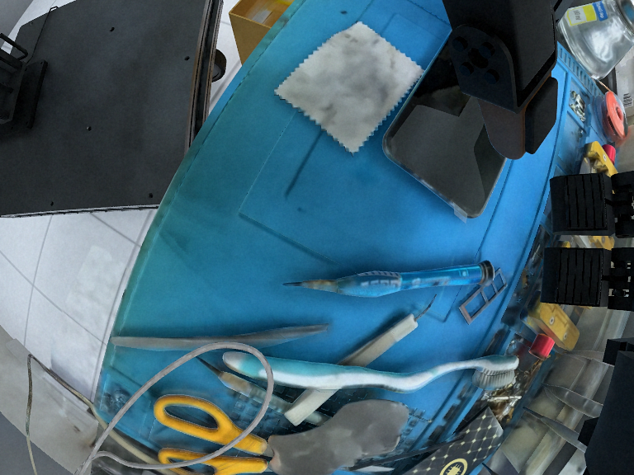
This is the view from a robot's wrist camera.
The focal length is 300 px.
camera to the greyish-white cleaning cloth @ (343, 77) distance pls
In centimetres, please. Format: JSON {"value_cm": 14.9}
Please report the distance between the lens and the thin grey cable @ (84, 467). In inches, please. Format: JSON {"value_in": 4.1}
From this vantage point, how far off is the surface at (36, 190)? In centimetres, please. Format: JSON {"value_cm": 40.6}
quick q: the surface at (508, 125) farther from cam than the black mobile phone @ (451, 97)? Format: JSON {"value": false}
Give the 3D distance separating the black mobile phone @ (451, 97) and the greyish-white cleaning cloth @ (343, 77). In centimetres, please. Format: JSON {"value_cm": 6.5}
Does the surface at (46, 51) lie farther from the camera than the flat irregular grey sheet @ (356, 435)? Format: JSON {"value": true}
